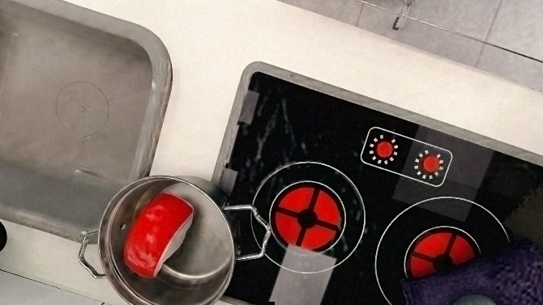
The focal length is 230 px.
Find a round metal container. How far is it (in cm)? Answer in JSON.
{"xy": [215, 226], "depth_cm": 18.0}
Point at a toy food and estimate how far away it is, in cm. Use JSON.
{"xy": [149, 240], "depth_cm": 15.2}
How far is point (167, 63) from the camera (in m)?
0.17
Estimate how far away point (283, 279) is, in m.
0.19
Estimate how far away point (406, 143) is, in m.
0.18
